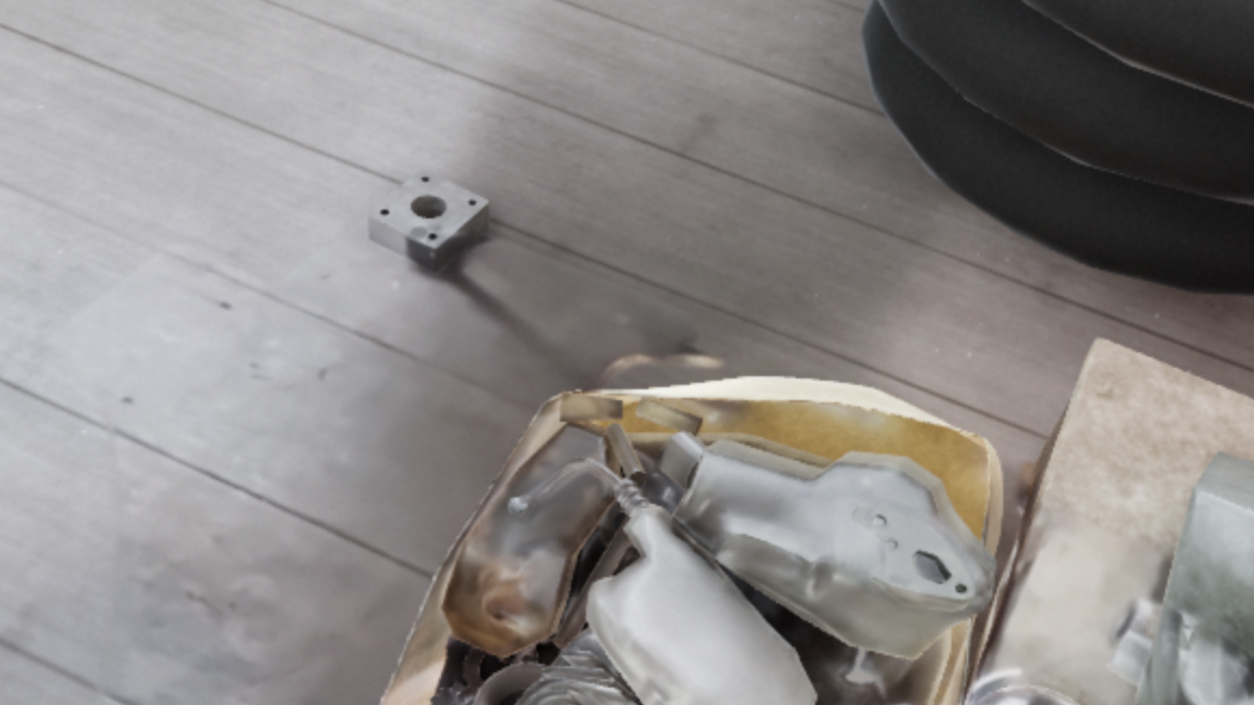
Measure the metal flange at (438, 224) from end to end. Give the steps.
Real size ≈ 7.5 cm
Opposite edges: (385, 198), (473, 242)
Size in pixels = √((473 − 385)² + (242 − 198)²) = 98 px
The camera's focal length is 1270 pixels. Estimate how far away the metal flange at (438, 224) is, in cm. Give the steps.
Distance from the camera = focal length × real size / size in pixels = 1270 × 7.5 / 98 = 97.2 cm
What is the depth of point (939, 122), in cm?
106.5
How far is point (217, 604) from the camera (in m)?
0.766
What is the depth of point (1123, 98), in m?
0.944
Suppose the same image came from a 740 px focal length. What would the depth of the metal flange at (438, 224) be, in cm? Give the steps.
Distance from the camera = focal length × real size / size in pixels = 740 × 7.5 / 98 = 56.6 cm
